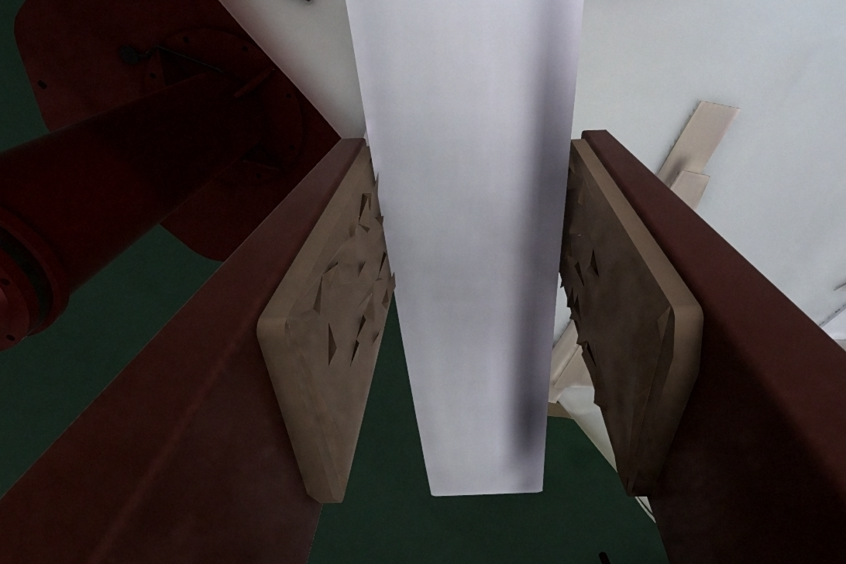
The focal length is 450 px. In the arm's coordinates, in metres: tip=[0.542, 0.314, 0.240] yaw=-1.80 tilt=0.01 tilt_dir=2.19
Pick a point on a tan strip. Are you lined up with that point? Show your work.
Tan strip: at (703, 140)
Spot straight below the gripper: (472, 57)
Offset right in the image: about 0.113 m
Offset up in the image: about -0.045 m
Image right, in the arm's axes = (cos(yaw), sin(yaw)) = (cos(-1.80), sin(-1.80)) = (-0.227, -0.974)
Image up, in the arm's axes = (-sin(yaw), cos(yaw)) = (0.974, -0.227)
Move = offset right * image right + offset up * image up = 0.113 * (-0.227, -0.974) + (-0.045) * (0.974, -0.227) = (-0.069, -0.100) m
Target = tip + move = (0.542, 0.314) + (-0.069, -0.100) = (0.473, 0.214) m
Length of the move = sqrt((-0.069)^2 + (-0.100)^2) = 0.121 m
Lined up (within 0.02 m)? 0.121 >= 0.02, so no
